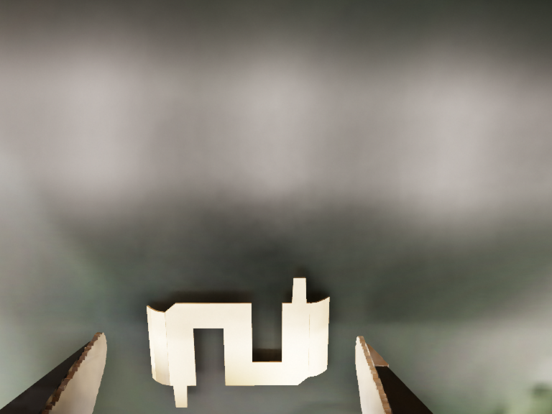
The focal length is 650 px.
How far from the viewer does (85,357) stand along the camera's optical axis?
8.8cm

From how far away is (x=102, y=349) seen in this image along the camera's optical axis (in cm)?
9.6

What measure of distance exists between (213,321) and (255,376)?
12mm

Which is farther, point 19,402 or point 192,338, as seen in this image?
point 192,338

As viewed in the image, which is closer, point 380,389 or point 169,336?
point 380,389

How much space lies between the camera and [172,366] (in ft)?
0.34

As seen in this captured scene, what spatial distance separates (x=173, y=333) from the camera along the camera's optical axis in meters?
0.10

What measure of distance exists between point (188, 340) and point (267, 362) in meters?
0.01

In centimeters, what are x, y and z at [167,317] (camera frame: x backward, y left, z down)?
(-10.2, 1.7, 1.7)

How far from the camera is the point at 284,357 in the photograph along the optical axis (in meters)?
0.10

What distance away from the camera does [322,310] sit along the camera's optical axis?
102 mm

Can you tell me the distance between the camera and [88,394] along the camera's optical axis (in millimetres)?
88

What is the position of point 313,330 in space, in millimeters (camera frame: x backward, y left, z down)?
(-103, -6, 19)

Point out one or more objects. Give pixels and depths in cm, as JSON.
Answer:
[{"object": "gold connector", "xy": [172, 333], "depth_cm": 10.3}]

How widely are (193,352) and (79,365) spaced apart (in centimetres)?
2.3

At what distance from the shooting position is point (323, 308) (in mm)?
102
